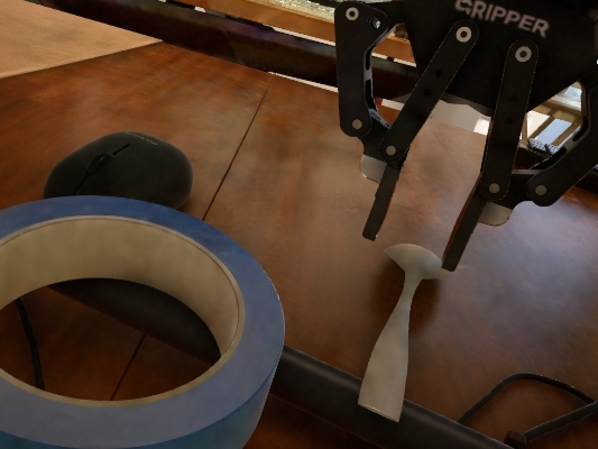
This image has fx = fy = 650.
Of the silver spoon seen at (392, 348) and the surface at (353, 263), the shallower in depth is the silver spoon seen at (392, 348).
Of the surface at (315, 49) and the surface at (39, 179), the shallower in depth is the surface at (39, 179).
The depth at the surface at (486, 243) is 0.46 m.
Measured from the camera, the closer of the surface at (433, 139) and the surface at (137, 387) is the surface at (137, 387).
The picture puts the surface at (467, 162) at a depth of 0.67 m.
